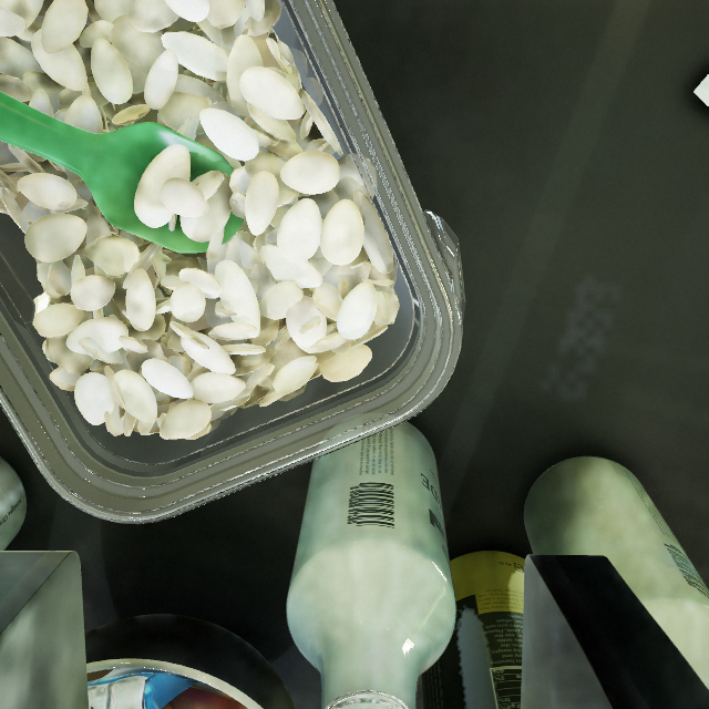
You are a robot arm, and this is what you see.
I need the approach-axis distance from the fingertips to the seed at pixel (x=142, y=402). -> I'd say 176 mm.
Looking at the image, how far left or right of the fingertips is the seed at pixel (x=142, y=402)? -> About 62 mm to the left.
Estimate how far the green scoop at pixel (x=79, y=152) sits to the left or right of the gripper tips. -> That's 74 mm to the left.
To aim at the surface at (x=150, y=362), where should the TCP go, across and up or down? -> 58 mm to the left and 0 mm up, then it's aligned.
Please give the horizontal and the vertical move that line up the jaws with the surface at (x=680, y=18). -> Needs 111 mm to the right and 109 mm up to point at the surface at (x=680, y=18).
